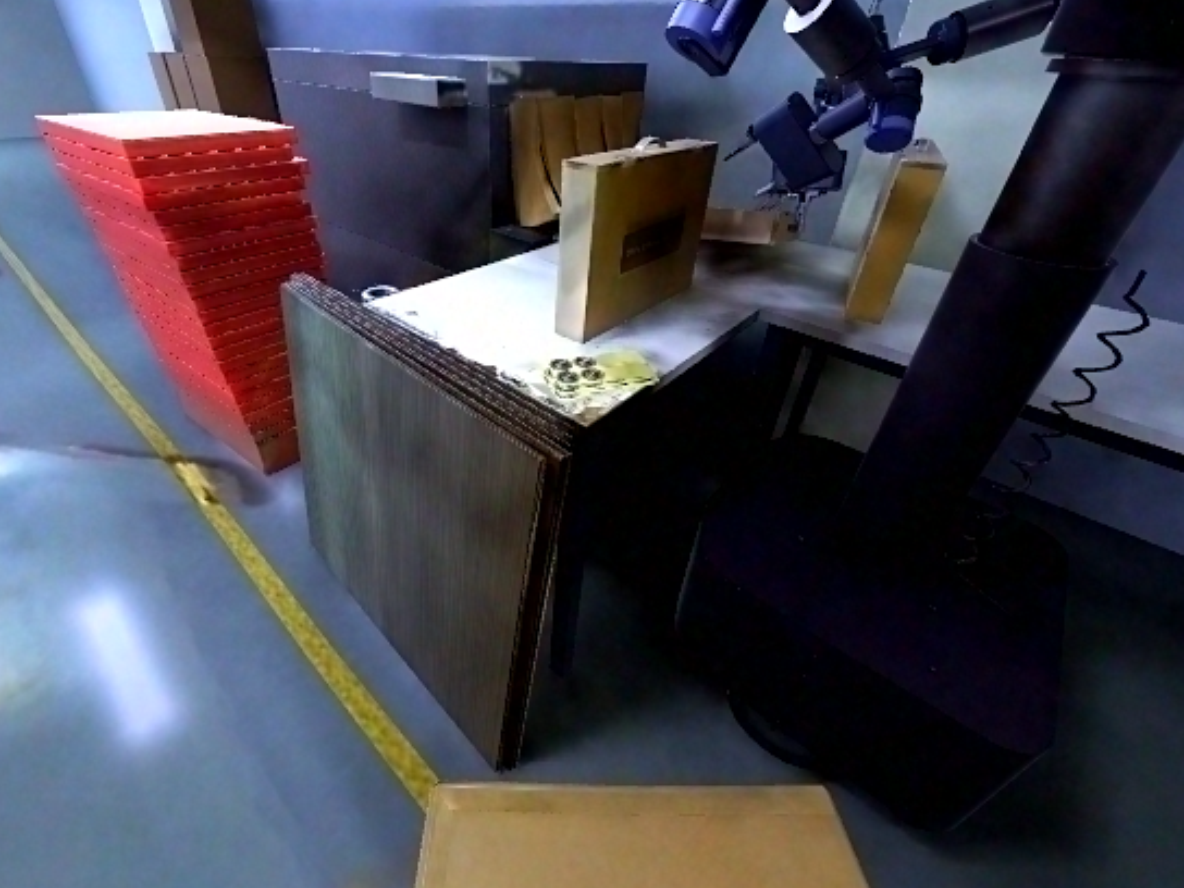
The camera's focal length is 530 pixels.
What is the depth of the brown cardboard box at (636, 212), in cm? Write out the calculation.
Actual size: about 32.0 cm
Edges: (632, 317), (640, 141)
Size in the image = sqrt((640 - 632)^2 + (317 - 141)^2) = 176 px
Depth = focal length * actual size / size in the image = 530 * 32.0 / 176 = 96.4 cm
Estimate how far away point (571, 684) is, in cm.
118.6
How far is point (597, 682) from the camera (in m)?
1.192
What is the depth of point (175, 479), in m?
1.694
